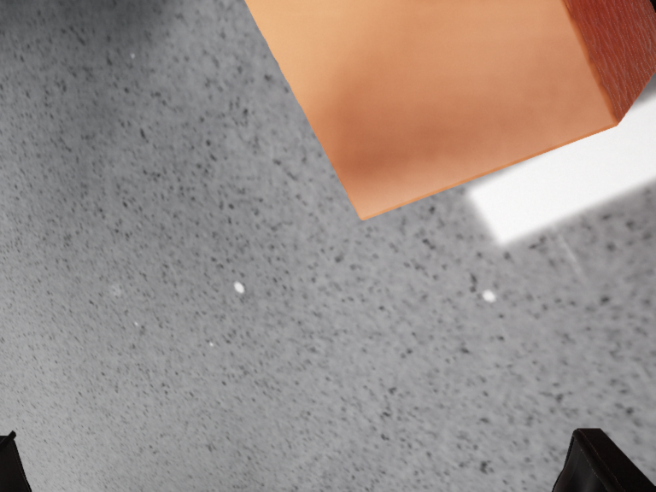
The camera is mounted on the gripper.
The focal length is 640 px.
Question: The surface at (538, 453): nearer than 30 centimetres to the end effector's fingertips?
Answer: Yes.

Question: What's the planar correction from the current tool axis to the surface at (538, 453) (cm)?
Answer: Right by 8.3 centimetres / down by 8.4 centimetres.

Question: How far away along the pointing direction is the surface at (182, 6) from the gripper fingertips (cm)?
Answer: ~16.1 centimetres.

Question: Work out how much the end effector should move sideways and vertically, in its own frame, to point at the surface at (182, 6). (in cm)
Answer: Left by 4.7 centimetres / up by 6.0 centimetres.

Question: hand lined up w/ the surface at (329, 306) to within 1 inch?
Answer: No.

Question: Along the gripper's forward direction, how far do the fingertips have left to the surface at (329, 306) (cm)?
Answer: ~13.2 centimetres.

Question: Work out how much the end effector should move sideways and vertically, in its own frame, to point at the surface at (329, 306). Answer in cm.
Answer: Right by 0.6 centimetres / down by 5.1 centimetres.

